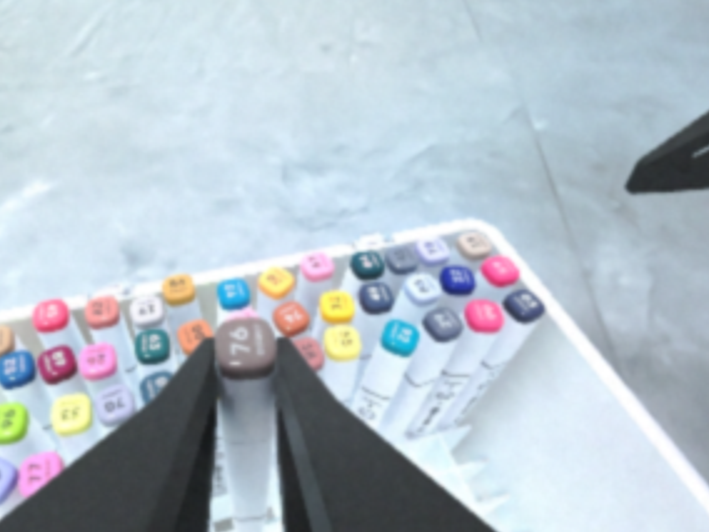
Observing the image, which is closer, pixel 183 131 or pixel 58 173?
pixel 58 173

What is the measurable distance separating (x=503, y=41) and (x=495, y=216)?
1.178 ft

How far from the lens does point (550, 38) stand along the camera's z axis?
0.753m

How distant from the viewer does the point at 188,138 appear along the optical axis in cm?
49.9

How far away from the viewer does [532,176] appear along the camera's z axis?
54.1cm

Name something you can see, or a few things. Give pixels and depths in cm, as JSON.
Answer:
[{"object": "white marker", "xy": [240, 345], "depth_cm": 9.9}]

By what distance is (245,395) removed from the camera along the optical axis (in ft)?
0.343

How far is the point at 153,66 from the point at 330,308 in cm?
53.6

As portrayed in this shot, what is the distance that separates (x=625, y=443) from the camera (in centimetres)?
20.7

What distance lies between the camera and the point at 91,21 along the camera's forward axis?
64.0cm

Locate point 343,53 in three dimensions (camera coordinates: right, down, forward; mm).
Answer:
(-29, -280, 661)

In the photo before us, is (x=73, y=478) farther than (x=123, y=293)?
No

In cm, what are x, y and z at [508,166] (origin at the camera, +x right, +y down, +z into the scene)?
(13.8, -10.1, 54.6)

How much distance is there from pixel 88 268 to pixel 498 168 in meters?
0.405

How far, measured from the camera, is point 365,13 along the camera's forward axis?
2.453 ft

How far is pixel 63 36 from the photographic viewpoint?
23.77 inches

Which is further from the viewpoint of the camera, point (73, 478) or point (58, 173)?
point (58, 173)

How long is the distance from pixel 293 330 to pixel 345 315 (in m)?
0.022
